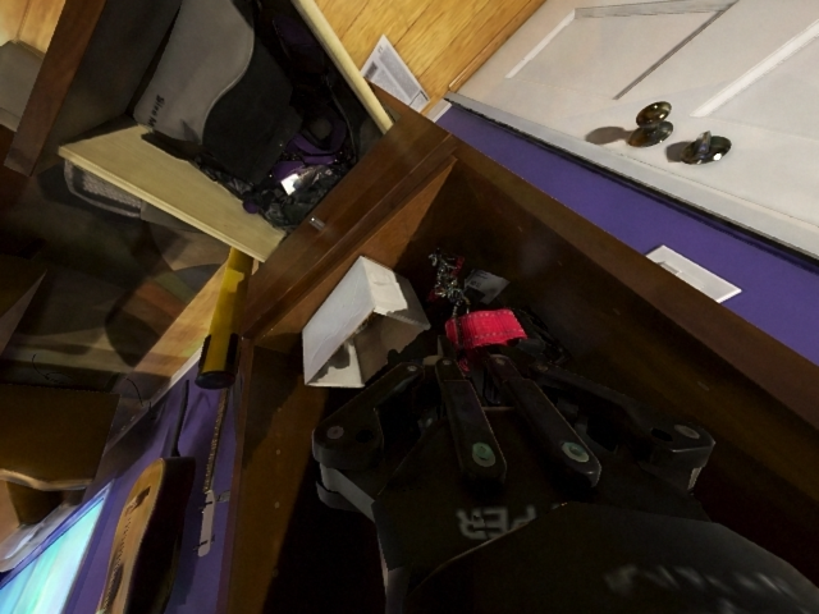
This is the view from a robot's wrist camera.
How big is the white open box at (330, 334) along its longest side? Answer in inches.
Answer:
6.7 inches
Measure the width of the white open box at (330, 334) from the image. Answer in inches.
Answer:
4.2 inches
